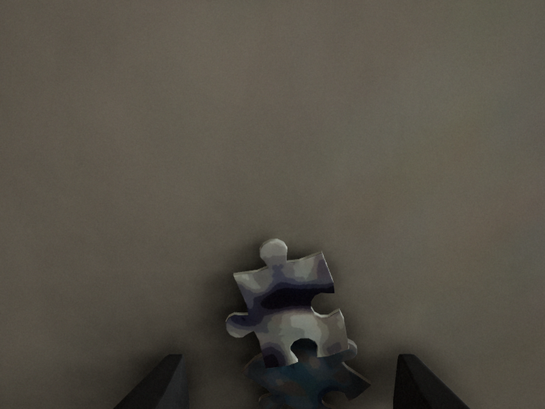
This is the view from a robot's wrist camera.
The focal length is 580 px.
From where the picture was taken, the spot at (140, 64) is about 84 mm away.
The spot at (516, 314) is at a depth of 103 mm.
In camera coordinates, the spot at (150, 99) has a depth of 86 mm.
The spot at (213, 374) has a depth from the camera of 113 mm.
